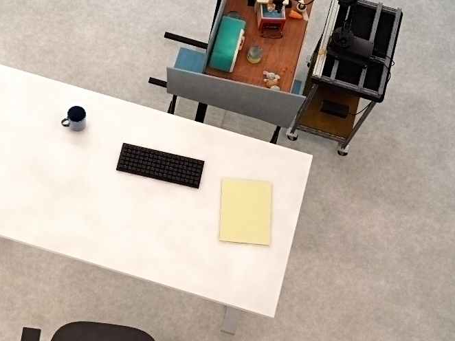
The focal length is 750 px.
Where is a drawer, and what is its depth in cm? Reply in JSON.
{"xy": [273, 23], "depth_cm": 351.7}
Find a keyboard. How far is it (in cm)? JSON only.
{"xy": [179, 165], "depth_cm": 320.7}
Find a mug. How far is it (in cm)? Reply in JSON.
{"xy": [75, 122], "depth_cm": 317.4}
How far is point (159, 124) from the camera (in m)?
3.294
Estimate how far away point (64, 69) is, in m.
4.191
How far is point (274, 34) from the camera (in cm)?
357.3
